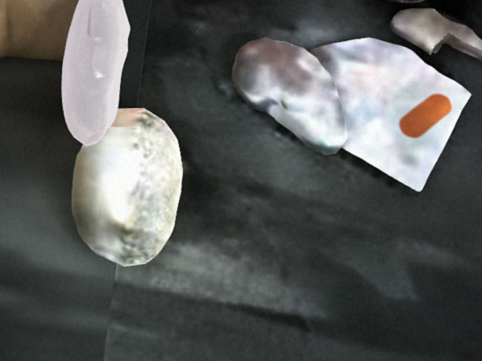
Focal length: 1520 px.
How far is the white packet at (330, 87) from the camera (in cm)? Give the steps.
Actual size ≈ 13.4 cm
Edges: (238, 51), (450, 134)
Size in pixels = √((450 - 238)² + (134 - 51)²) = 228 px
Depth = focal length · actual size / size in pixels = 1520 · 13.4 / 228 = 89.3 cm
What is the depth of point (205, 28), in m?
0.935
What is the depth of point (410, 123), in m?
0.892
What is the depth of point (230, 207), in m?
0.874
